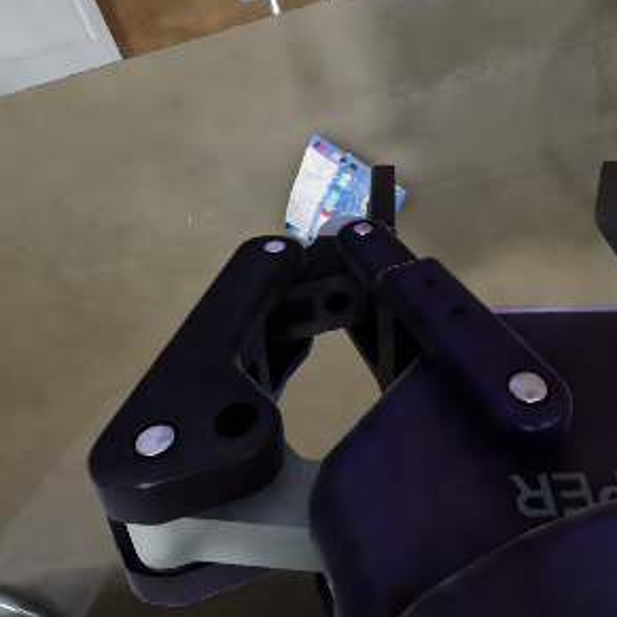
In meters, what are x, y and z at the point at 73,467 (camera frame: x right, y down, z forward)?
(-0.192, 0.123, 0.584)

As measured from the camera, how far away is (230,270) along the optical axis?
0.11 m

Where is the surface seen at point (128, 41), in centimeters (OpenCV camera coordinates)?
(-40.0, -62.0, 125.2)

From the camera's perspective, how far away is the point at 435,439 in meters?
0.08

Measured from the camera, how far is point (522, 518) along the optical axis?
68mm

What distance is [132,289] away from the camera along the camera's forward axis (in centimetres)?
45.9

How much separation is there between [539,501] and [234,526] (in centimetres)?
3.9

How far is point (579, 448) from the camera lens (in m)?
0.07

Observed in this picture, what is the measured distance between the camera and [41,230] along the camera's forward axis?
444 mm

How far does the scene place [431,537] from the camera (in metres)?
0.07

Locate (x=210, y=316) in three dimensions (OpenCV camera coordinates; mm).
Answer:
(-15, 0, 103)

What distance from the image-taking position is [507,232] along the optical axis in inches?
14.36

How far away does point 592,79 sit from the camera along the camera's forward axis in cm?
29.2

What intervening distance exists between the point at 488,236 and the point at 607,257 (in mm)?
87

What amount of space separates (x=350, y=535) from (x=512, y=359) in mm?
30

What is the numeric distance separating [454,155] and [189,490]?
1.012 feet
